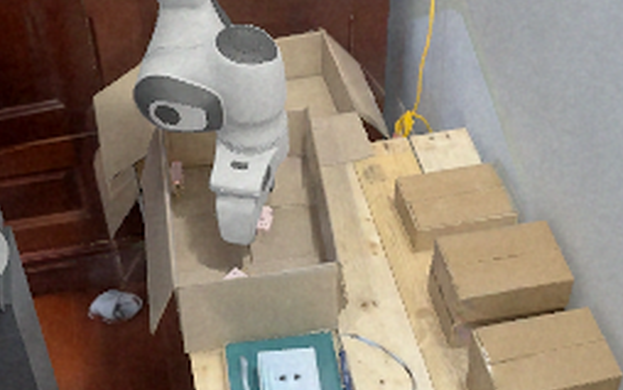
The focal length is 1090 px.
**Question:** For my depth test, please say which of point 109,160 and the closed cardboard box seen at 518,361 is the farther object.
**Answer:** Looks like point 109,160.

**Question:** Find the distance between point 40,74 and the camera. In centimetres, please.
**Answer:** It's about 175 cm away.

**Question:** Where along the depth axis is point 533,234, counting from the camera? In centimetres, please.
**Answer:** About 134 cm from the camera.

**Question:** depth of point 467,288
In centimetres, please.
**Answer:** It's roughly 128 cm from the lens.

